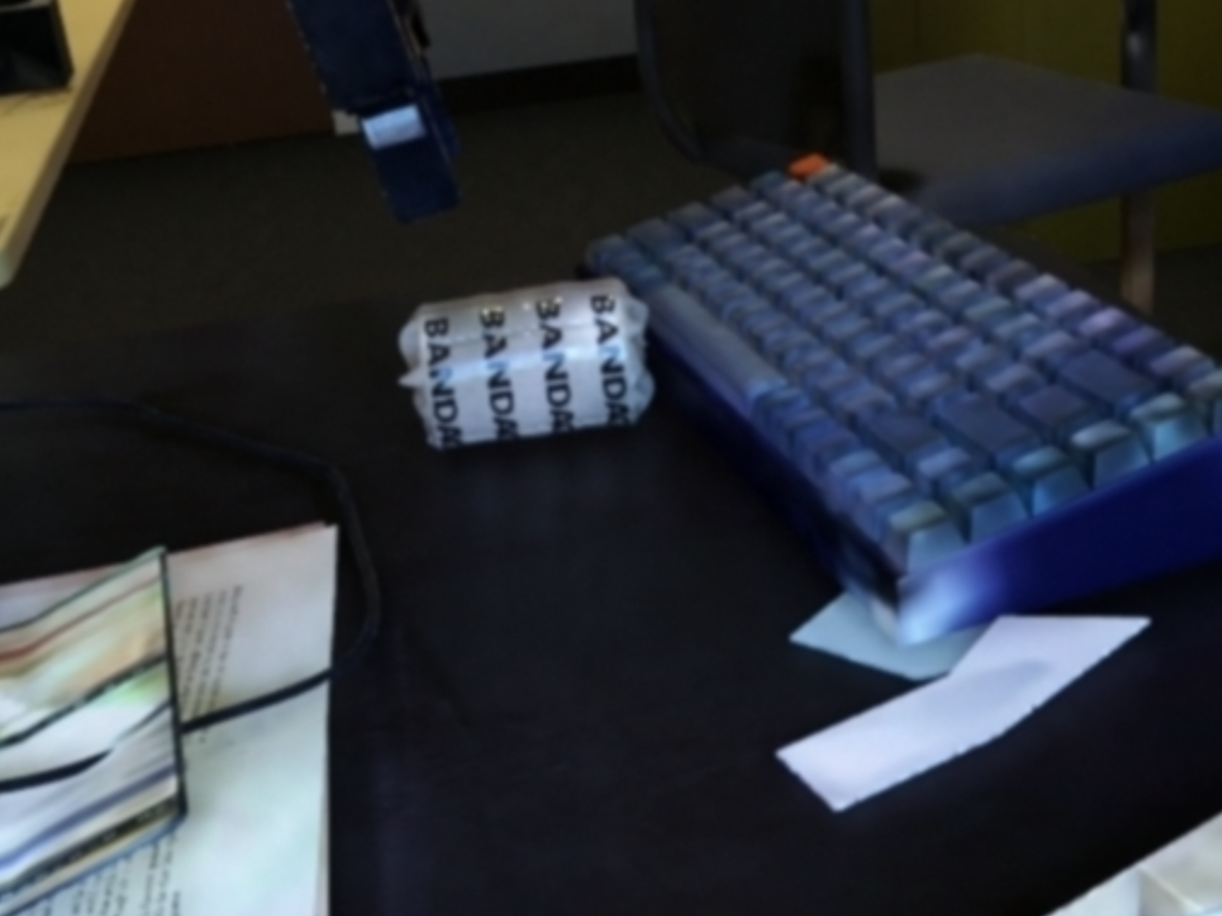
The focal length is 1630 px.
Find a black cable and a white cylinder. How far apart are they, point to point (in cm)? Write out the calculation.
Black cable: pixel (369, 635), depth ≈ 45.5 cm
White cylinder: pixel (606, 382), depth ≈ 56.5 cm
Offset across the image ≈ 9.3 cm
Depth offset = 56.5 - 45.5 = 11.0 cm
Distance = sqrt(offset across the image^2 + depth offset^2) = sqrt(9.3^2 + 11.0^2) = 14.4 cm
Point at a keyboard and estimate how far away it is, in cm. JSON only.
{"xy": [902, 459], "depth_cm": 46.5}
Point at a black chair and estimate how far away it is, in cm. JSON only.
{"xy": [712, 8], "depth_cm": 174.5}
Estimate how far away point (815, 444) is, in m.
0.48
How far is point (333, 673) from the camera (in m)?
0.43
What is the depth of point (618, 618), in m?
0.47
